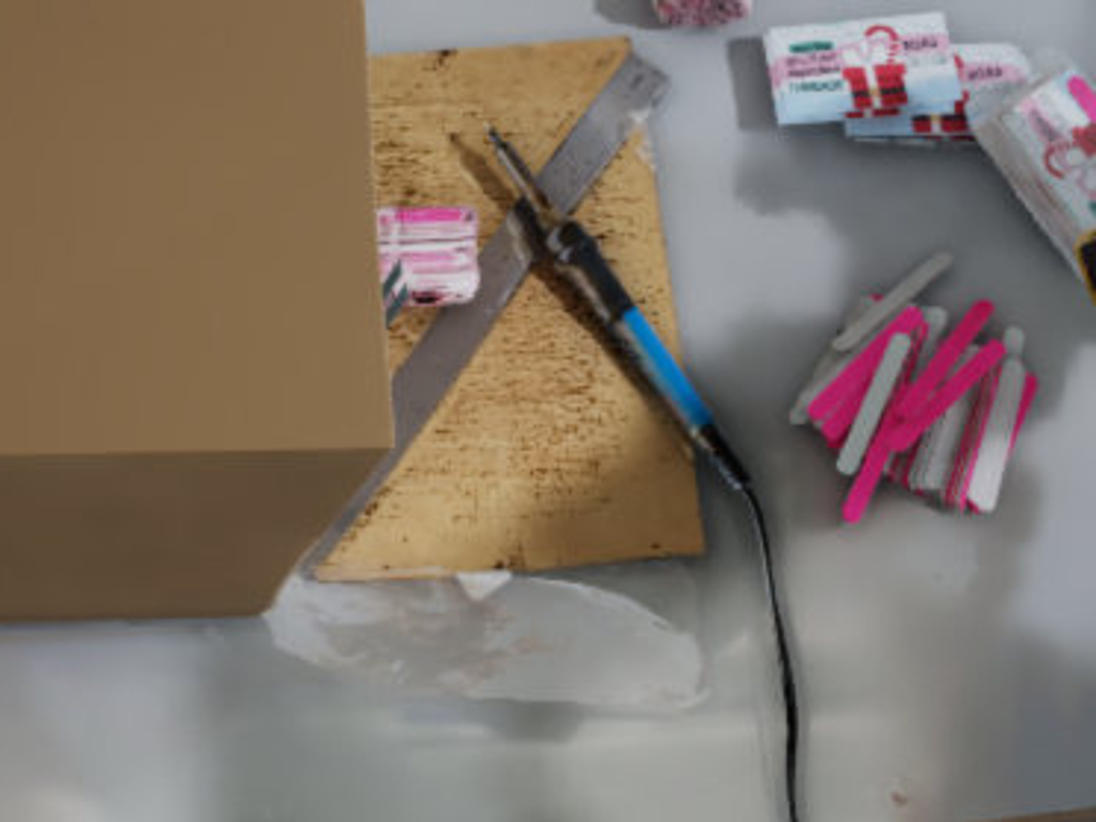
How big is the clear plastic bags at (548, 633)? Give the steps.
Physical size ≈ 20.3 cm
Opposite edges: (271, 633), (700, 633)
Size in the image = 700 − 271 = 429 px
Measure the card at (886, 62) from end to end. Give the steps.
Physical size ≈ 8.9 cm
Opposite edges: (777, 73), (951, 56)
Size in the image = √((951 − 777)² + (73 − 56)²) = 175 px
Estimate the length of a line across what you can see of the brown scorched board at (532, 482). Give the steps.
Physical size ≈ 12.0 cm
Opposite edges: (436, 412), (638, 559)
Size in the image = √((638 − 436)² + (559 − 412)²) = 250 px
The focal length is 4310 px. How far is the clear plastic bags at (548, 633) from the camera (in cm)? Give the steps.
Distance = focal length × physical size ÷ size in the image = 4310 × 20.3 ÷ 429 = 203.9 cm
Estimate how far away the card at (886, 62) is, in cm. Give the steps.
Distance = focal length × physical size ÷ size in the image = 4310 × 8.9 ÷ 175 = 219.2 cm
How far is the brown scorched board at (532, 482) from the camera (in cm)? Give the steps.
Distance = focal length × physical size ÷ size in the image = 4310 × 12.0 ÷ 250 = 206.9 cm
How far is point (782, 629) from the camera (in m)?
2.020
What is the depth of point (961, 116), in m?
2.138
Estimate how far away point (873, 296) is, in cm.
210.8
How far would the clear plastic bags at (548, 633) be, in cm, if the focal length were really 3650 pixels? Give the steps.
Distance = focal length × physical size ÷ size in the image = 3650 × 20.3 ÷ 429 = 172.7 cm
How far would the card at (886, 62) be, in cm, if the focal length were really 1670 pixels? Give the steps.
Distance = focal length × physical size ÷ size in the image = 1670 × 8.9 ÷ 175 = 84.9 cm
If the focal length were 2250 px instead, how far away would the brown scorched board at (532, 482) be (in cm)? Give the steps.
Distance = focal length × physical size ÷ size in the image = 2250 × 12.0 ÷ 250 = 108.0 cm
